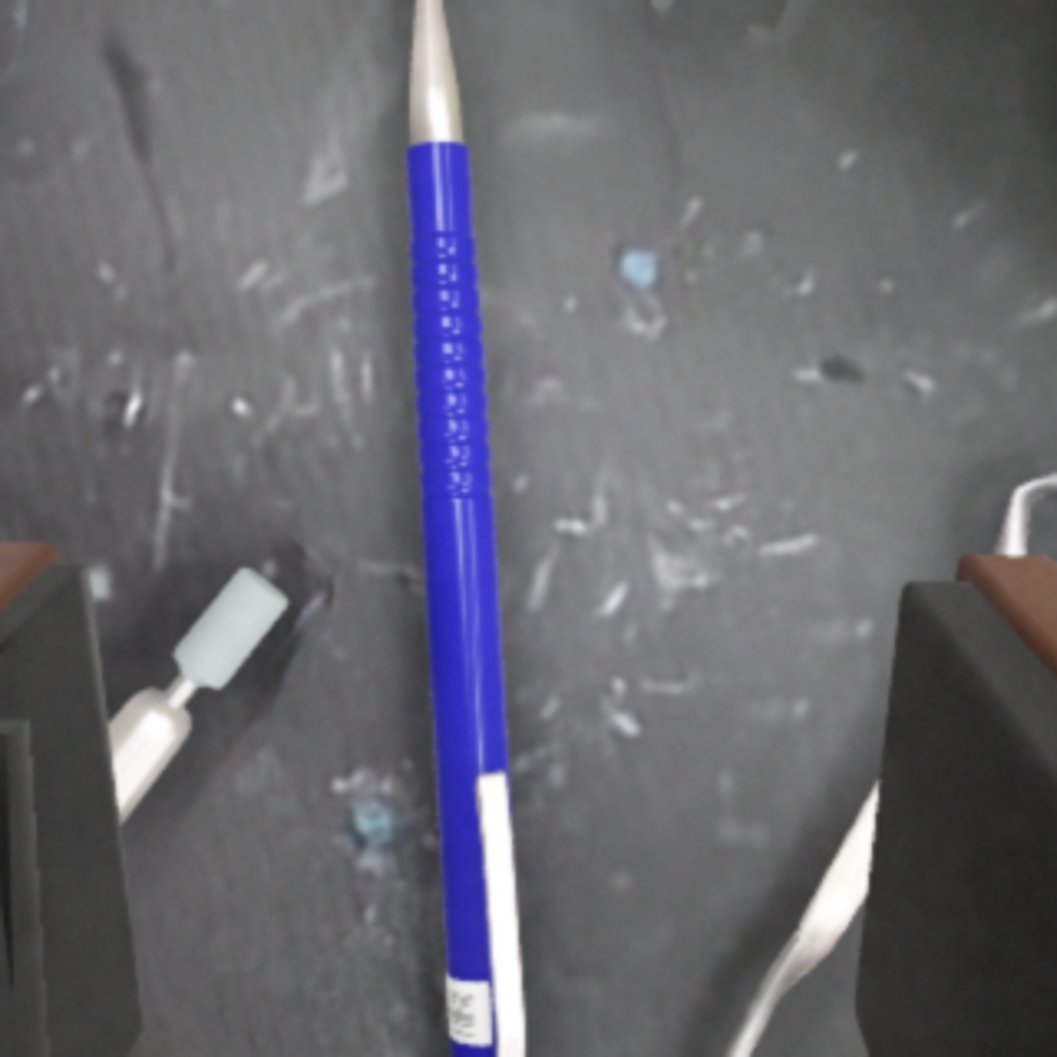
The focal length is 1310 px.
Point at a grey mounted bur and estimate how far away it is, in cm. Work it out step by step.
Location: (249, 599)
Edge pixels: (168, 706), (267, 581)
Apparent size = sqrt((267 - 168)**2 + (706 - 581)**2) = 159 px
True size ~ 1.7 cm
Distance from the camera = focal length * true size / apparent size = 1310 * 1.7 / 159 = 14.0 cm
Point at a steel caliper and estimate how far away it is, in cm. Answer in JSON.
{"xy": [837, 910], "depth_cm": 14.0}
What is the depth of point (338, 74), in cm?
14.6
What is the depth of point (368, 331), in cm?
14.6
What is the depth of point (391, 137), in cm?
14.6
